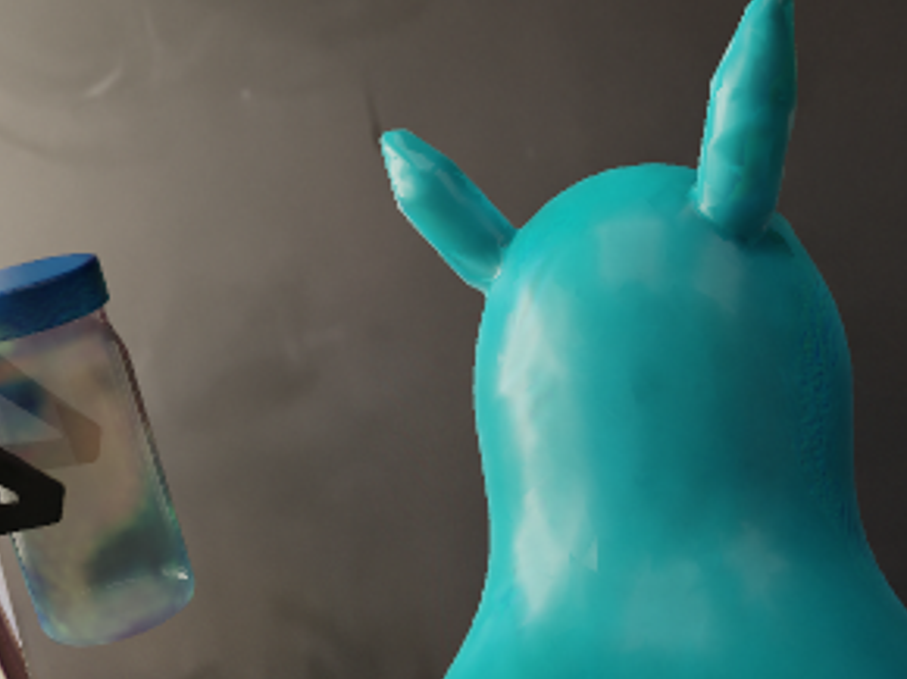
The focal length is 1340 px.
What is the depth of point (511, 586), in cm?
50.8
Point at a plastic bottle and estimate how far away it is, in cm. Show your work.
Pixel: (70, 583)
Edges: (33, 335), (122, 637)
Size in pixels = √((122 − 33)² + (637 − 335)²) = 315 px
True size ≈ 11.2 cm
Depth = focal length × true size / size in pixels = 1340 × 11.2 / 315 = 47.6 cm
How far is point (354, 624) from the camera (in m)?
0.86
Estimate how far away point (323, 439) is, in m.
0.84
